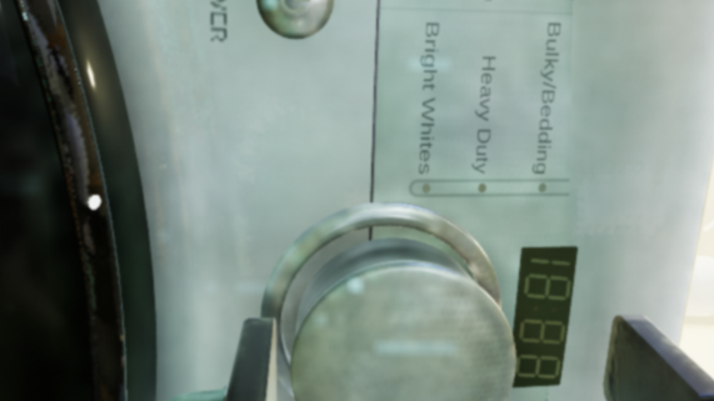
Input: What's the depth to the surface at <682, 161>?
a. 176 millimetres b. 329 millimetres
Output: a
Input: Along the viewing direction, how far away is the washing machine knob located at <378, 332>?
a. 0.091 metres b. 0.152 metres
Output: b
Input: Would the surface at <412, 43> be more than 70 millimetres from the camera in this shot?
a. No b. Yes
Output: b
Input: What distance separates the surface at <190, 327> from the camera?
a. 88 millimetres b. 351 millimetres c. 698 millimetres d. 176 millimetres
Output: d
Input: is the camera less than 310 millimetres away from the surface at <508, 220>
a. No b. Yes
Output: b
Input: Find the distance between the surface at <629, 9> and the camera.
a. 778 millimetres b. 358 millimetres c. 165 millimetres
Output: c
